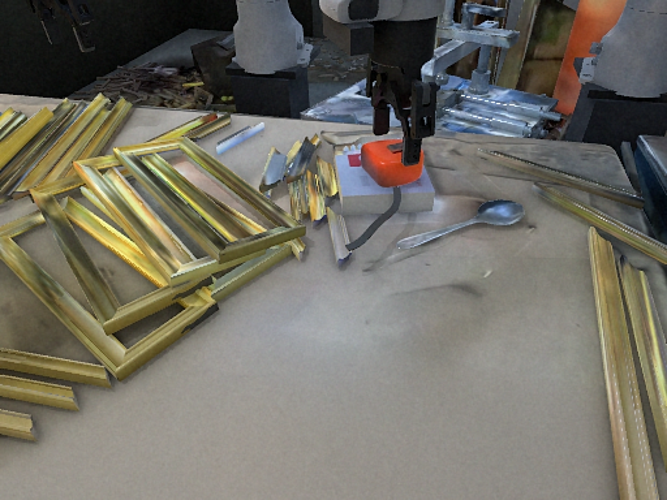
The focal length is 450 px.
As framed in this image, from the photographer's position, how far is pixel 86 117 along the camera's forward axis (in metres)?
0.851

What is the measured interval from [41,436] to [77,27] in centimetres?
62.3

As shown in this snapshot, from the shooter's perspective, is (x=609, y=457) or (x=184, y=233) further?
(x=184, y=233)

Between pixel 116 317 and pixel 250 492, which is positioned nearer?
pixel 250 492

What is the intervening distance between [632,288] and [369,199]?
1.000 feet

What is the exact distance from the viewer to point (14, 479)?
347 mm

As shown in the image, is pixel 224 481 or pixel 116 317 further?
pixel 116 317

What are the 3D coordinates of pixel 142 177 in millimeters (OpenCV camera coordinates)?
(-254, -96, 605)

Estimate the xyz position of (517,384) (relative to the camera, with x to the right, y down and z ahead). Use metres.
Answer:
(0.161, 0.118, 0.398)

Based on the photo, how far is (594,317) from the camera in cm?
45.4

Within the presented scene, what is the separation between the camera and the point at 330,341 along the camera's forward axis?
440 millimetres

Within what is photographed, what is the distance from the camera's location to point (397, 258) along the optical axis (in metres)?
0.532

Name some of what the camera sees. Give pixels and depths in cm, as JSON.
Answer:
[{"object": "long gold molding strip", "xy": [641, 472], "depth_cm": 33.0}, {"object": "steel spoon", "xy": [495, 208], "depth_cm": 59.5}, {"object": "orange tape measure", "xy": [387, 151], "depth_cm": 59.1}]

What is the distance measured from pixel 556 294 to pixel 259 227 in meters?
0.347

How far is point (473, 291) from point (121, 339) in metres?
0.365

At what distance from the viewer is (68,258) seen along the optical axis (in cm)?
51.0

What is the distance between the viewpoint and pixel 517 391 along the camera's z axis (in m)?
0.393

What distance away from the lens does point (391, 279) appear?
505 millimetres
